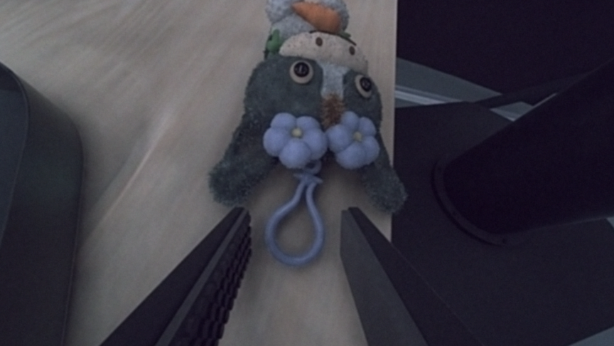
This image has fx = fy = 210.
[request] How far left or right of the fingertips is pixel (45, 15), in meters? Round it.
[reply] left by 0.19 meters
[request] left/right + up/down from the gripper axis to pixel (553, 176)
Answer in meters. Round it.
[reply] right by 0.30 meters / down by 0.02 meters
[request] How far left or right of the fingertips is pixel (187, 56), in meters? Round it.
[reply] left by 0.08 meters
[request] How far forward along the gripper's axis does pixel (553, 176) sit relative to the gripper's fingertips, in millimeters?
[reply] roughly 164 millimeters
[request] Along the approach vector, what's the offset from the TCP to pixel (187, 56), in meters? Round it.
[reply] roughly 0.08 meters
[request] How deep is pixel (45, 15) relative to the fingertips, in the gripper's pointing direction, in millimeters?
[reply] roughly 94 millimeters
